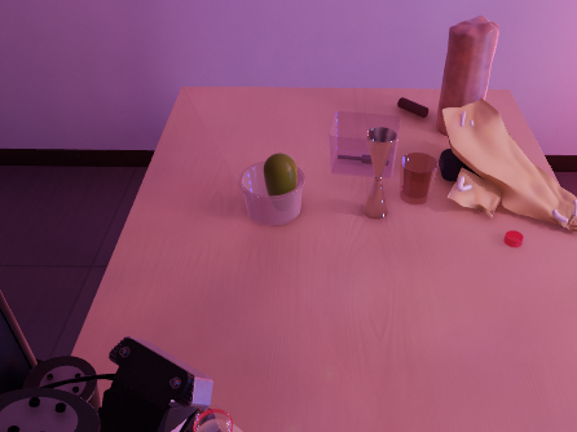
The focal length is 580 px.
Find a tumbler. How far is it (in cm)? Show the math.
Pixel: (414, 192)
Edges: (417, 204), (419, 152)
Span in pixels = sqrt((419 - 417)^2 + (204 - 152)^2) = 52 px
Physical span: about 9.5 cm
Depth = focal length * physical span / span in pixels = 580 * 9.5 / 52 = 106.0 cm
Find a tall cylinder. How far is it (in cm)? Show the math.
Pixel: (478, 42)
Edges: (443, 72), (488, 79)
Span in pixels = sqrt((488 - 443)^2 + (79 - 72)^2) = 46 px
Physical span: about 9.0 cm
Depth = focal length * physical span / span in pixels = 580 * 9.0 / 46 = 113.5 cm
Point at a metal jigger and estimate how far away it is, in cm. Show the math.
Pixel: (379, 135)
Edges: (378, 219), (381, 126)
Span in pixels = sqrt((381 - 378)^2 + (219 - 126)^2) = 93 px
Physical span: about 16.4 cm
Depth = focal length * physical span / span in pixels = 580 * 16.4 / 93 = 102.3 cm
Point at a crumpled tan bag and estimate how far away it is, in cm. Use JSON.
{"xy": [470, 123], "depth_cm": 110.4}
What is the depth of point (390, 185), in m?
1.11
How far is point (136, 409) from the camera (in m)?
0.37
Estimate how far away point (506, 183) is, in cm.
103.9
